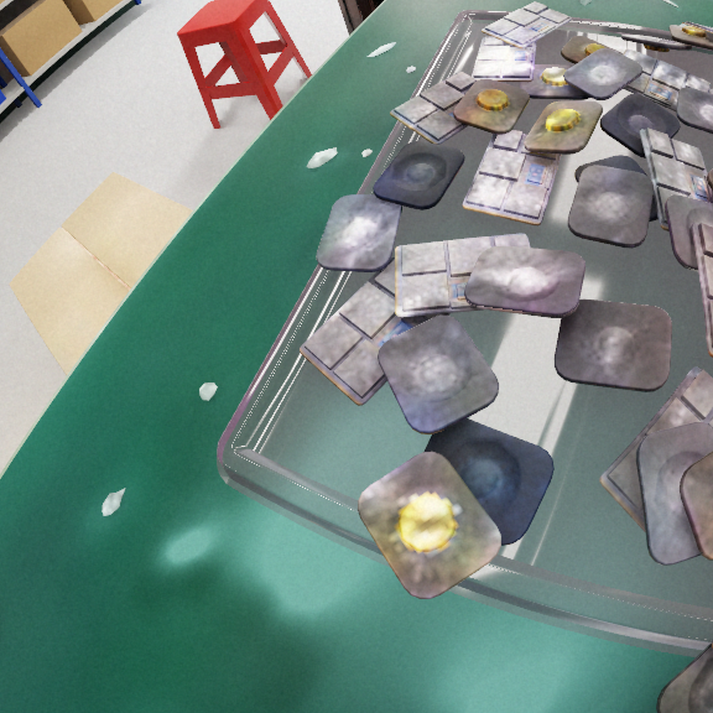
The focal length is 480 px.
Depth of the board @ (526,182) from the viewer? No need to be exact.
around 23 centimetres
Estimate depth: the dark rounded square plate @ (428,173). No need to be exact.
around 24 centimetres
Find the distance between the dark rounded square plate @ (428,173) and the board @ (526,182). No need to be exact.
around 5 centimetres
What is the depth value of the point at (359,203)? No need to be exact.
around 24 centimetres
